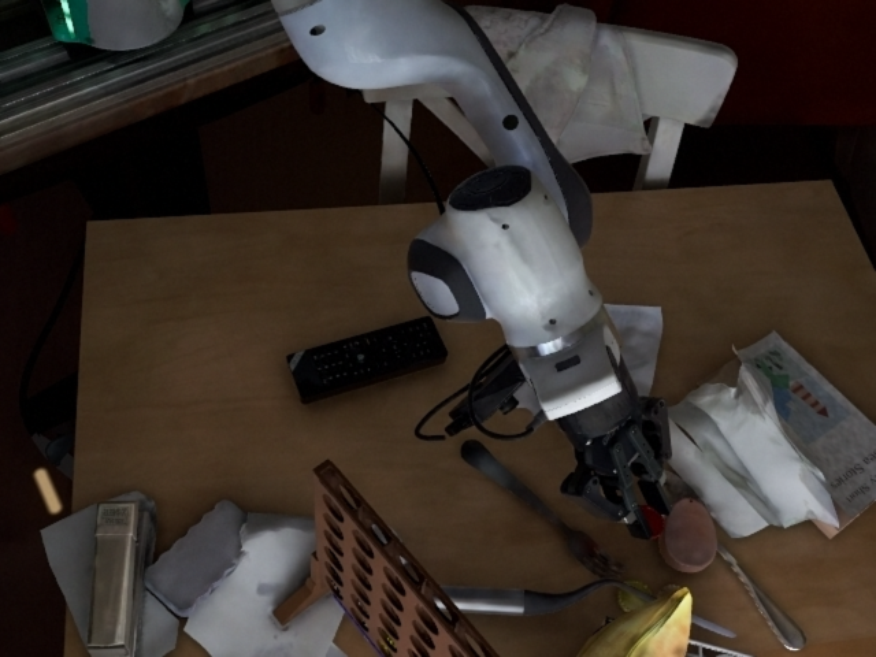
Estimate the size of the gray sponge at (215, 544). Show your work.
Physical span ≈ 10.6 cm
Endpoints: (160, 600), (246, 514)
Span in the image = √((246 - 160)² + (600 - 514)²) = 122 px
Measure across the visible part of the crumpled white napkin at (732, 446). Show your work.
Physical span ≈ 15.3 cm
Endpoints: (699, 386), (777, 525)
Span in the image = √((777 - 699)² + (525 - 386)²) = 159 px
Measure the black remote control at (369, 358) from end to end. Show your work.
Physical span ≈ 16.2 cm
Endpoints: (291, 381), (442, 338)
Span in the image = √((442 - 291)² + (381 - 338)²) = 157 px
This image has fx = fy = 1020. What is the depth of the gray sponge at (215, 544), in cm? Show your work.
Distance = focal length × physical span / span in the image = 1020 × 10.6 / 122 = 88.6 cm
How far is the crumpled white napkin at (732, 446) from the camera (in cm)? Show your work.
Distance = focal length × physical span / span in the image = 1020 × 15.3 / 159 = 98.2 cm
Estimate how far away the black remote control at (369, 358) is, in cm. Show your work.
Distance = focal length × physical span / span in the image = 1020 × 16.2 / 157 = 105.2 cm
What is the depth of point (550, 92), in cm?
117.0
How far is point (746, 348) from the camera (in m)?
1.085
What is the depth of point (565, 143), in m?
1.244
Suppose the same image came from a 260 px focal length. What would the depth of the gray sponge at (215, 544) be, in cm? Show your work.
Distance = focal length × physical span / span in the image = 260 × 10.6 / 122 = 22.6 cm
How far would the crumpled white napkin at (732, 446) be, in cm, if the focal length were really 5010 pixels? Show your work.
Distance = focal length × physical span / span in the image = 5010 × 15.3 / 159 = 482.1 cm
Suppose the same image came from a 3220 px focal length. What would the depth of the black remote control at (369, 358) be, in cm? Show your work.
Distance = focal length × physical span / span in the image = 3220 × 16.2 / 157 = 332.3 cm
